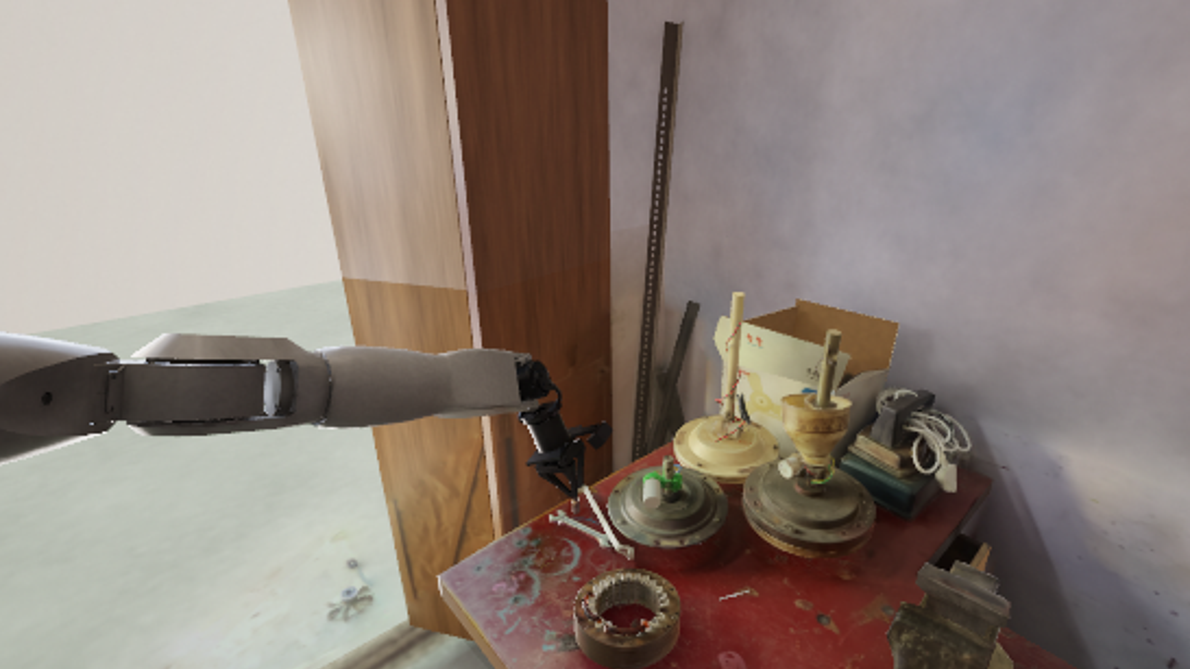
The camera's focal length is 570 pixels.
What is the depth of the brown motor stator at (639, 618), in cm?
74.9
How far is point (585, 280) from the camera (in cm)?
148.2
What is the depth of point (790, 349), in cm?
106.7
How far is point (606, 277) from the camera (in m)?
1.550
